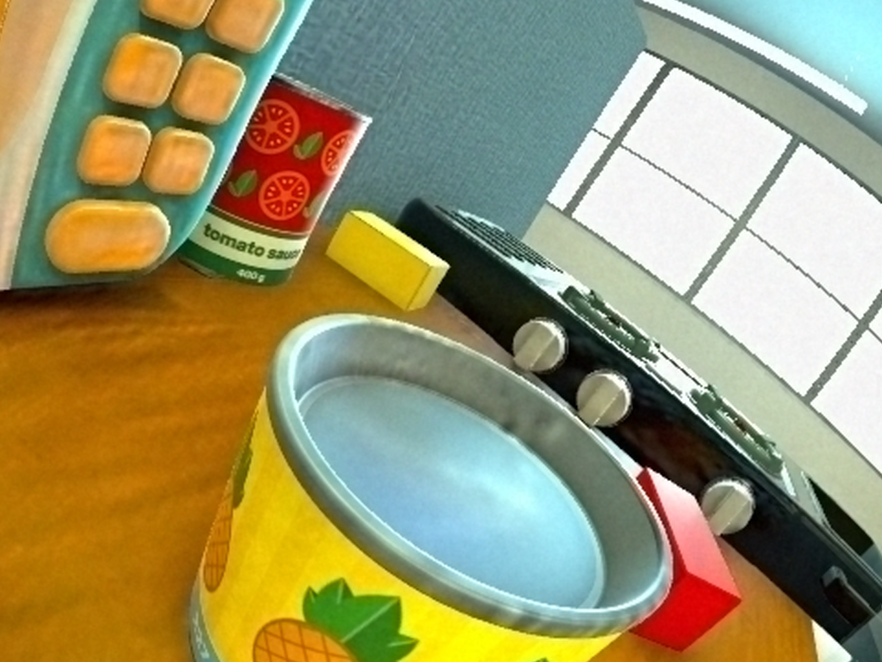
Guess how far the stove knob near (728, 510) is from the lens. Somewhere near 24.5 centimeters.
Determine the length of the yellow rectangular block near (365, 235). Approximately 6.6 centimeters.
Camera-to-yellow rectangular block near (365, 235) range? I'd say 26.3 centimeters.
